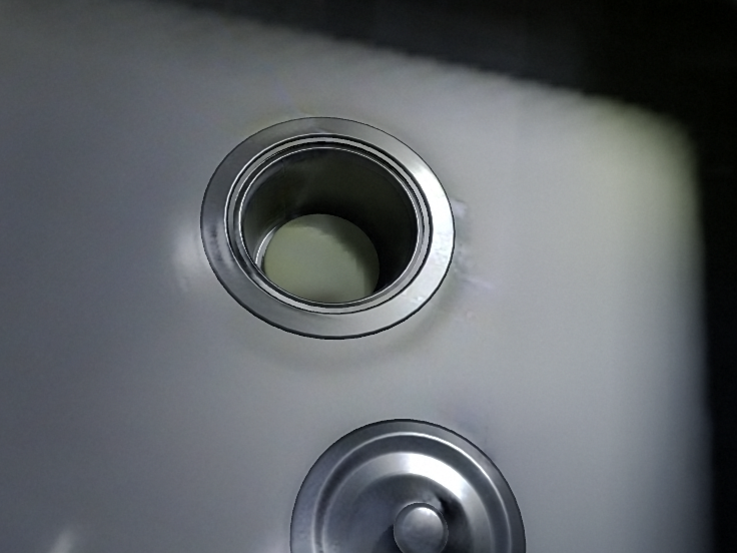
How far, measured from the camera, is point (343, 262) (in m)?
0.304

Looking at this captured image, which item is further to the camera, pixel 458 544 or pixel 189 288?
pixel 189 288

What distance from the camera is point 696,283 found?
28.2 centimetres

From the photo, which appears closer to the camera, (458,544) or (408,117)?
(458,544)

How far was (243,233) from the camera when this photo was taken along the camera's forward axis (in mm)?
265

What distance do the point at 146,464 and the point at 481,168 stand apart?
6.95 inches

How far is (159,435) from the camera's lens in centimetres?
22.4

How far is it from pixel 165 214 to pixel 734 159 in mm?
249

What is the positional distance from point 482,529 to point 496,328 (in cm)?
7.4

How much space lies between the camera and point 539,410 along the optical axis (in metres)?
0.248

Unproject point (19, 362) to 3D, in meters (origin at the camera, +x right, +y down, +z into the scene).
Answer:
(-0.119, 0.029, 0.227)

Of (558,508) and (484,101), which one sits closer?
(558,508)

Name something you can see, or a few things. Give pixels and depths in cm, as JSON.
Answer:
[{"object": "steel sink strainer", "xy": [409, 502], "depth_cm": 21.9}]

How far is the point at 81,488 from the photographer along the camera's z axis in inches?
8.37

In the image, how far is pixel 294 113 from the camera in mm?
290

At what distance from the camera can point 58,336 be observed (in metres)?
0.233

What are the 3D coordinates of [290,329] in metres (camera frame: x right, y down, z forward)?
(-0.028, 0.019, 0.246)

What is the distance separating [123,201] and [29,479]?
0.350 feet
